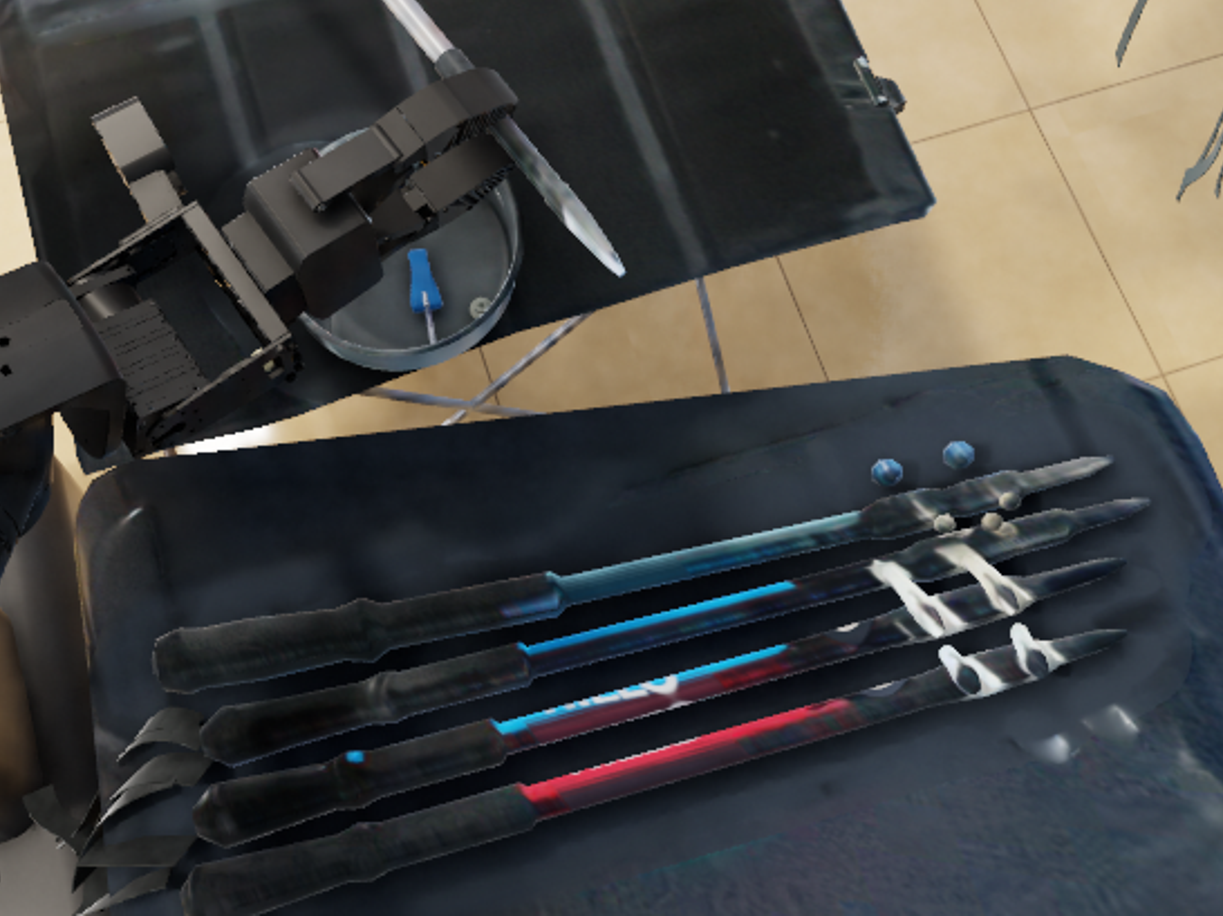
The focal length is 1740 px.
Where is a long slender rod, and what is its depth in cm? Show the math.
Position in the image: (404, 836)
Edges: (181, 903), (1115, 629)
Span in pixels = sqrt((1115 - 181)**2 + (903 - 629)**2) = 973 px
True span ~ 58.0 cm
Distance = focal length * true span / span in pixels = 1740 * 58.0 / 973 = 103.7 cm
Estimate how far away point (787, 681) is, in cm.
108.3
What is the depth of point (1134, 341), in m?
1.670
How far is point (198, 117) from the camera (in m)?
1.153
